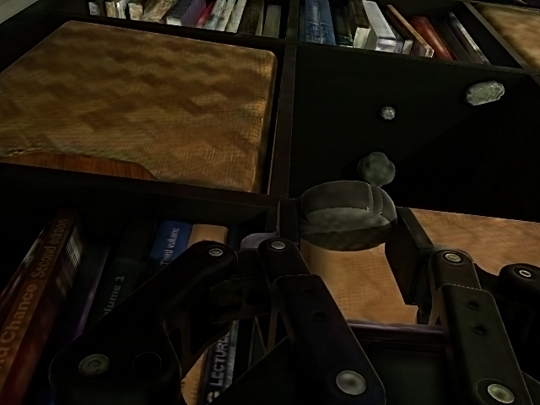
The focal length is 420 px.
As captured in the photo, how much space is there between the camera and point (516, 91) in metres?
0.622

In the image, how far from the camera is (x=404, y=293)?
0.145 meters

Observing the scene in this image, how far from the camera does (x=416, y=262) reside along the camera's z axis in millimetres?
135

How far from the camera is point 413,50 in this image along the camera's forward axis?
0.750 metres

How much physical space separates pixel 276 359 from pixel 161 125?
0.371 metres

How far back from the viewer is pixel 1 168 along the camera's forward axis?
337 millimetres

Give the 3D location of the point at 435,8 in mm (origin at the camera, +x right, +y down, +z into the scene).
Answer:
(346, -406, 879)

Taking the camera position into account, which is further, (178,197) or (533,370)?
(178,197)

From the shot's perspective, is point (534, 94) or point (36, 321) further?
point (534, 94)

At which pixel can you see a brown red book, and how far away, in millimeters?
(24,326), 269 millimeters

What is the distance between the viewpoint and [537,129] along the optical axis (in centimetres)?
56.6

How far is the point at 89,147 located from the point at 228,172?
129mm

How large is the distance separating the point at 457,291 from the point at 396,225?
0.060 metres

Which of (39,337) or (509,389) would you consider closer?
(509,389)

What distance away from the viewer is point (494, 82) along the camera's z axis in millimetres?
605

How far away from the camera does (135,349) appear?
84 millimetres

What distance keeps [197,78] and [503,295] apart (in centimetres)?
45.2

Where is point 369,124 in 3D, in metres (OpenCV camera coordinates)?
(0.160, -0.125, 0.674)
